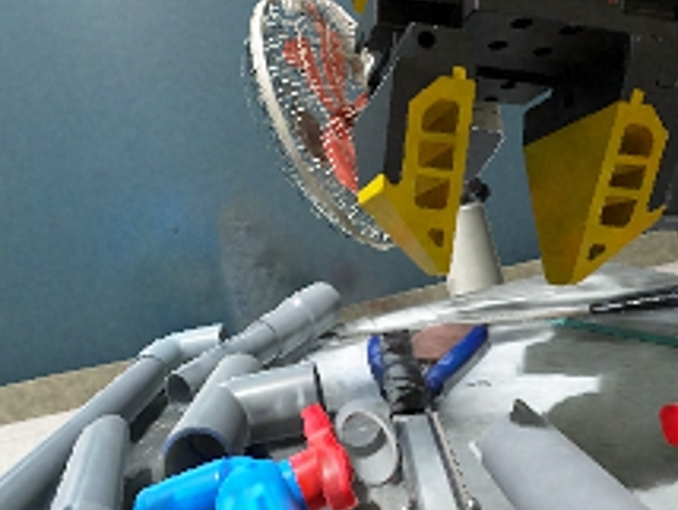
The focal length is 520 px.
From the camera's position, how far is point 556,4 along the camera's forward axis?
0.491 ft

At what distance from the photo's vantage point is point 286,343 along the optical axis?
397 millimetres

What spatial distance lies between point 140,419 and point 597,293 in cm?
34.0

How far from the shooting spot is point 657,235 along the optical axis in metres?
1.516

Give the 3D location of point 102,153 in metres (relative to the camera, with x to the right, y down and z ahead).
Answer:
(-0.611, -0.277, 1.288)

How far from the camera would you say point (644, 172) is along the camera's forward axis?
0.167 meters

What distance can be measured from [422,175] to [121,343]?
4.437ft

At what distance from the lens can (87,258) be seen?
132.6 centimetres

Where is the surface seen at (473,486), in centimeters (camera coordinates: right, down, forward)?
(4.8, 8.1, 20.2)

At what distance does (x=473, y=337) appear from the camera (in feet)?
1.106

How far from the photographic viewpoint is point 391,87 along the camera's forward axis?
0.482 ft

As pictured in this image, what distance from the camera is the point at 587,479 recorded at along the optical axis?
0.477ft

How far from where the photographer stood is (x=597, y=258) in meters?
0.174

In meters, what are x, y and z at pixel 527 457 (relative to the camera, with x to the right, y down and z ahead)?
(0.055, 0.057, 0.164)
